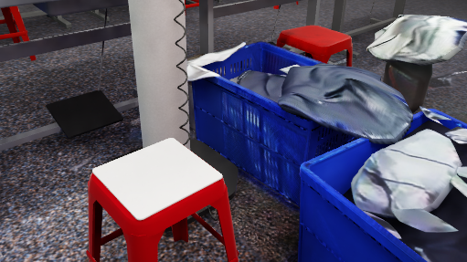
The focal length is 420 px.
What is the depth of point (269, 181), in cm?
173.5
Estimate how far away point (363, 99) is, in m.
1.445
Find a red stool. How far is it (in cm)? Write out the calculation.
Location: (315, 42)
Edge pixels: (280, 31), (352, 54)
Apparent size = √((352 - 280)² + (54 - 31)²) = 76 px
Actual size ≈ 38.1 cm
Depth = focal length · actual size / apparent size = 420 · 38.1 / 76 = 210.6 cm
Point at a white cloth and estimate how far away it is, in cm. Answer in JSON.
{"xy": [193, 64], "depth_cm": 181.1}
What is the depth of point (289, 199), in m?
1.671
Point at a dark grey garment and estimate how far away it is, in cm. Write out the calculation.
Location: (313, 97)
Edge pixels: (285, 78), (412, 121)
Apparent size = √((412 - 285)² + (121 - 78)²) = 134 px
Actual size ≈ 48.3 cm
Depth = focal length · actual size / apparent size = 420 · 48.3 / 134 = 151.4 cm
